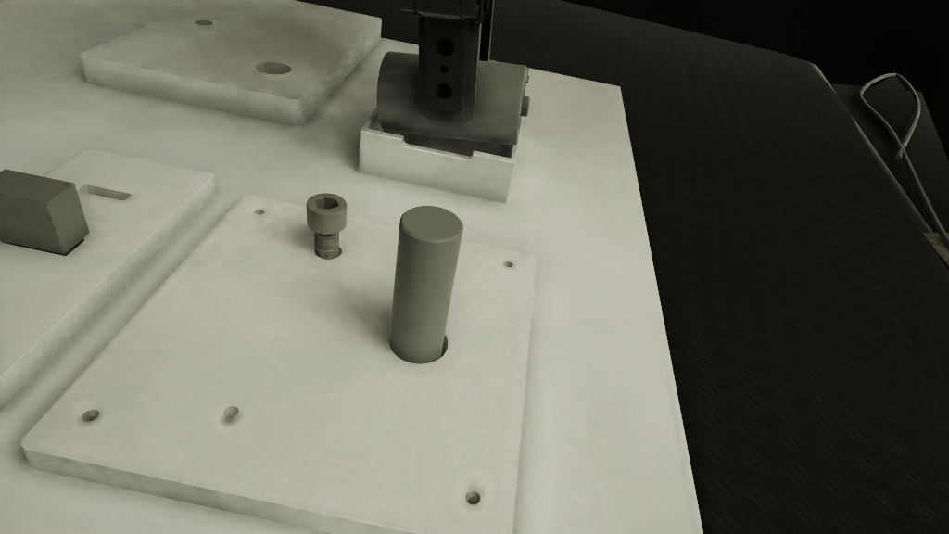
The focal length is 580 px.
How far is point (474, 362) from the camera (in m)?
0.16
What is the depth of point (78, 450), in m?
0.13
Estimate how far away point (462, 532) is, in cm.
12.5
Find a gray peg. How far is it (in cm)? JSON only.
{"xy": [417, 304], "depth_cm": 14.7}
